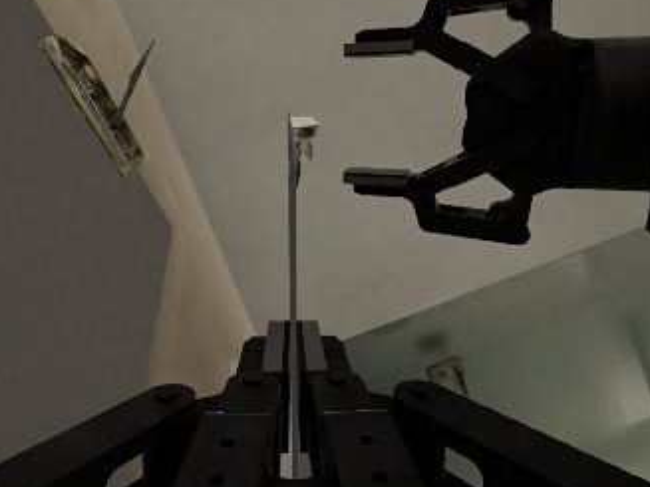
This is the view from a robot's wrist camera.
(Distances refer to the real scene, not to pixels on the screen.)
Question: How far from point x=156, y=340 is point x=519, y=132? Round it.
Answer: around 10 in

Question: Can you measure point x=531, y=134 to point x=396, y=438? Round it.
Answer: around 8 in

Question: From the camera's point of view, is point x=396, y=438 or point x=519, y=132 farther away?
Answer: point x=519, y=132

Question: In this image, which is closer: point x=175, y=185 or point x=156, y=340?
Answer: point x=156, y=340

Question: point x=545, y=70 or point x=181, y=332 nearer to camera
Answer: point x=545, y=70

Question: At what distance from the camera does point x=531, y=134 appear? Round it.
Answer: around 10 in

